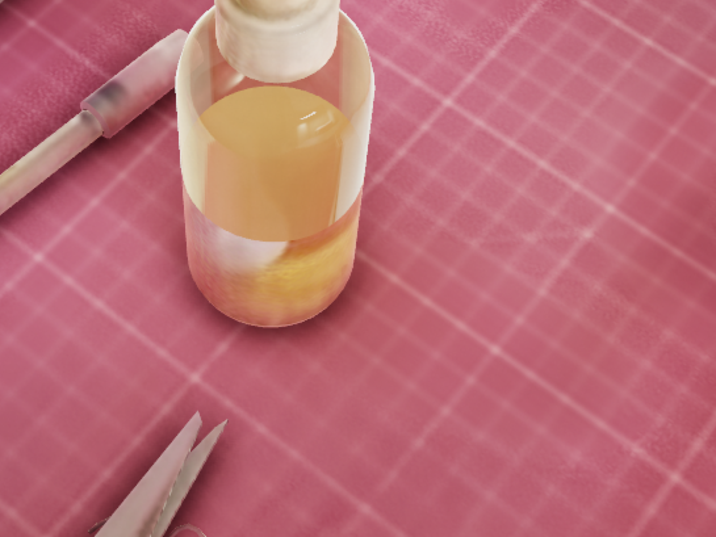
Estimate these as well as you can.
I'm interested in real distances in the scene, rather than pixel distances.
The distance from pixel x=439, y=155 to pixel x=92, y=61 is 9.5 cm.
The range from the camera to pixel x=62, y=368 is 36.5 cm.
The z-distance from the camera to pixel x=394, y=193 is 39.3 cm.
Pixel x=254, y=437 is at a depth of 36.0 cm.
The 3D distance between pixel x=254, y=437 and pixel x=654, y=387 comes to 9.5 cm.
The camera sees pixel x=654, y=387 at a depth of 37.2 cm.
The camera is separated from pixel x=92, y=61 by 40.7 cm.
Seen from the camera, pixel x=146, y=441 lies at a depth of 35.8 cm.
